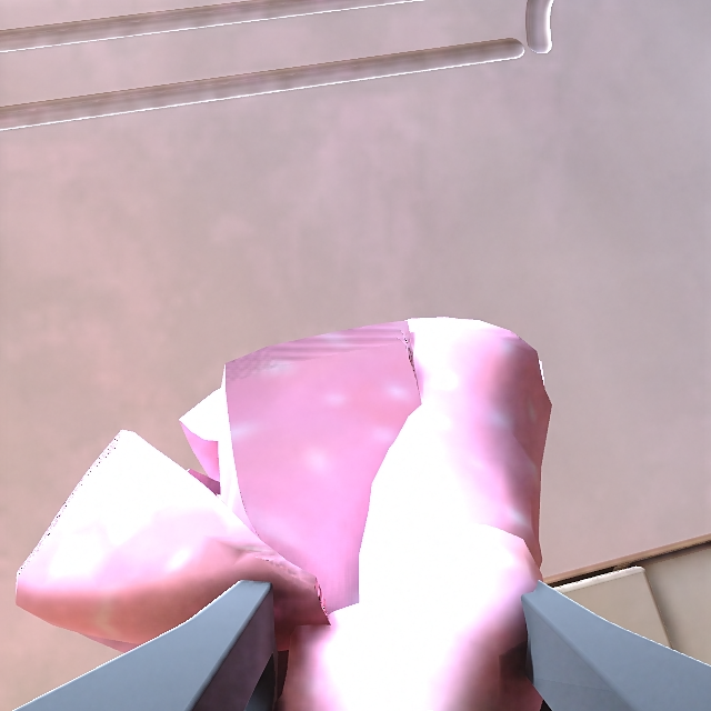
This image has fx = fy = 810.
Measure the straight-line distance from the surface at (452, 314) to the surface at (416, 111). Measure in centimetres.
11.1 centimetres.
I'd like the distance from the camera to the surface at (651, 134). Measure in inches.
16.5 inches.
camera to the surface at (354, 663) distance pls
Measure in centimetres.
10.2 centimetres.
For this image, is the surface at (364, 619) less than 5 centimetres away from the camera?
No.
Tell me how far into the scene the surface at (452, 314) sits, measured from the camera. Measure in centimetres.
37.3 centimetres.
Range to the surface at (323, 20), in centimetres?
42.3 centimetres.
